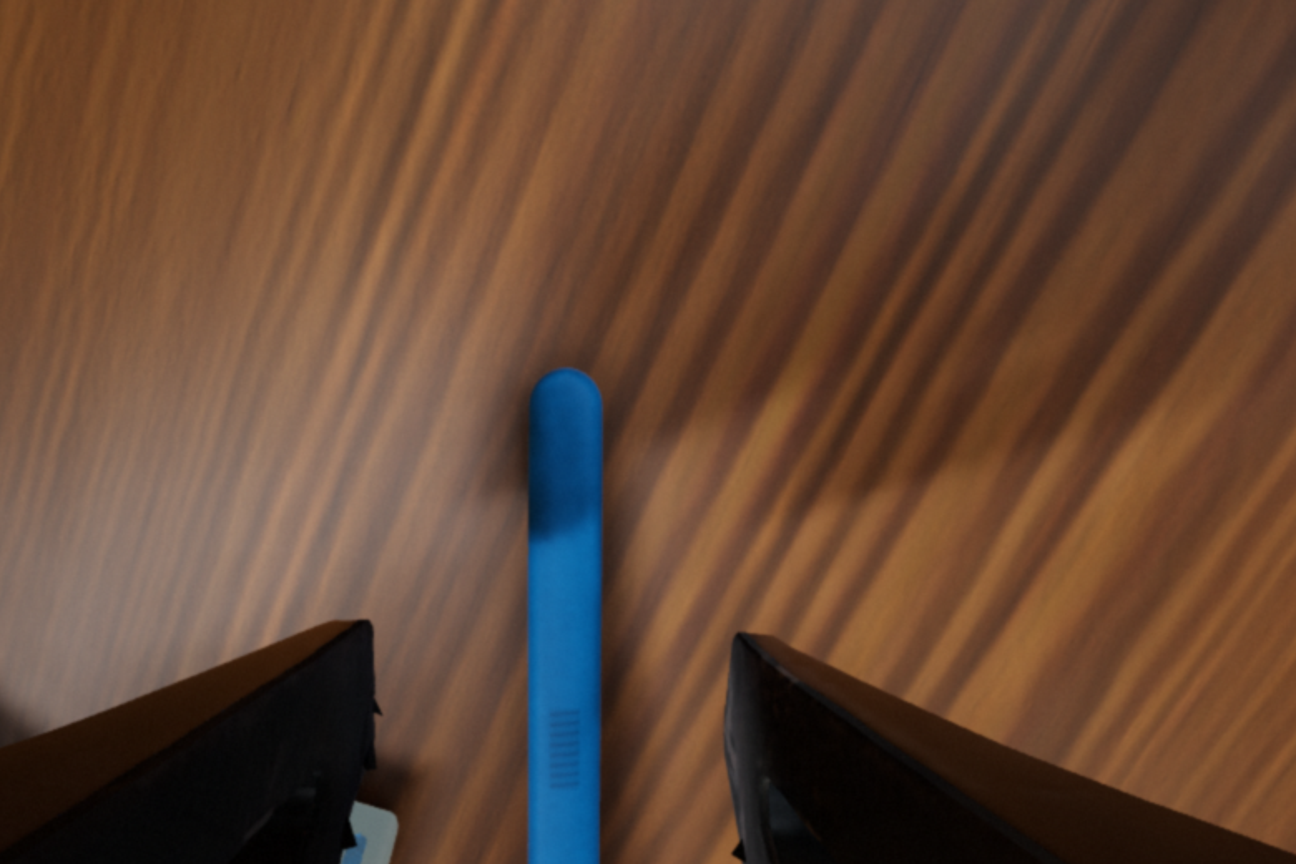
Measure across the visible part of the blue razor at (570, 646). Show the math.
Actual size ≈ 1.0 cm
Opposite edges: (528, 646), (601, 646)
Size in pixels = 601 − 528 = 73 px
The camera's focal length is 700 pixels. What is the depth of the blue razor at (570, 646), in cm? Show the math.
Depth = focal length × actual size ÷ size in pixels = 700 × 1.0 ÷ 73 = 9.6 cm
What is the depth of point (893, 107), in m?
0.09
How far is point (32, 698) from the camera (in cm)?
11.2
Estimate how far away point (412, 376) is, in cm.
10.0
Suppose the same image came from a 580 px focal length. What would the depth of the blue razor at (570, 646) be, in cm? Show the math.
Depth = focal length × actual size ÷ size in pixels = 580 × 1.0 ÷ 73 = 7.9 cm
